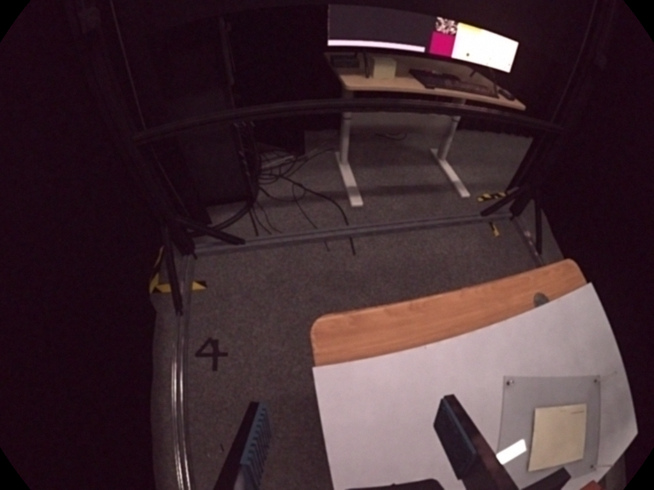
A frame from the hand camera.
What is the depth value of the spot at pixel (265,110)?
approximately 0.781 m

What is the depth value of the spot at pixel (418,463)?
approximately 0.306 m

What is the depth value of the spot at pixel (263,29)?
approximately 1.171 m

